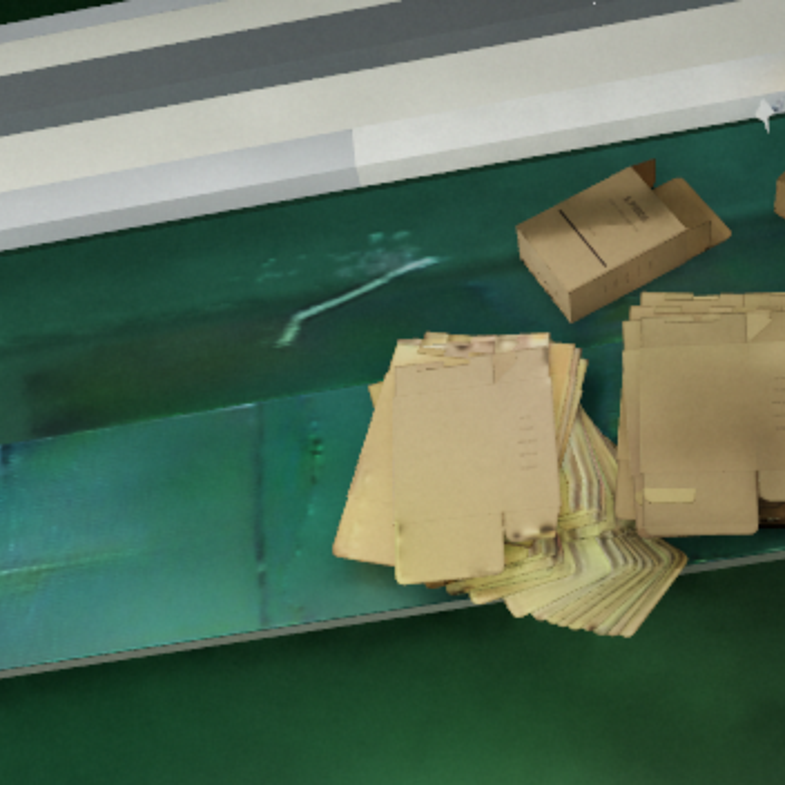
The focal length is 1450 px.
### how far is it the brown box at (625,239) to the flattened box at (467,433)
Around 0.43 meters

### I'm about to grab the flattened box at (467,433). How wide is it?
Around 0.25 meters

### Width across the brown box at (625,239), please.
Around 0.19 meters

